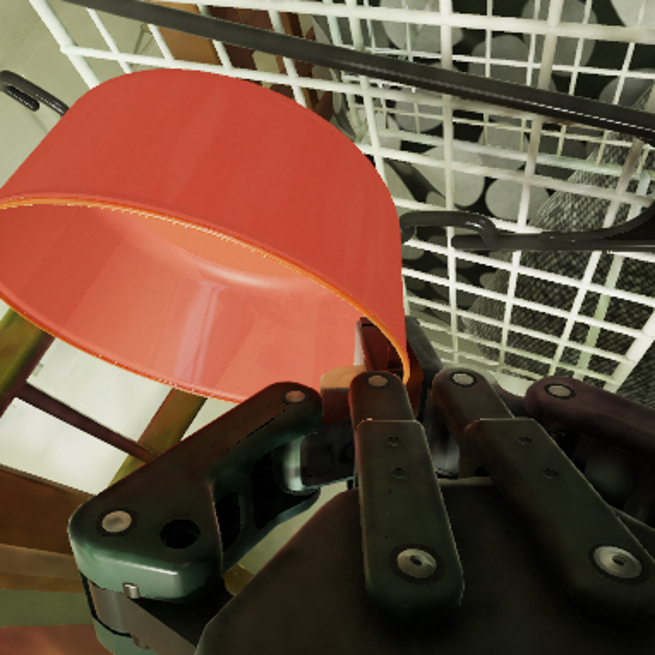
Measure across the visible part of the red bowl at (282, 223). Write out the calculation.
True size: about 8.6 cm
Edge pixels: (22, 164), (404, 307)
Apparent size = sqrt((404 - 22)^2 + (307 - 164)^2) = 408 px
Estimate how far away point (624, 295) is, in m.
0.219
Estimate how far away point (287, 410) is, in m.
0.115
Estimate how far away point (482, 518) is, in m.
0.090
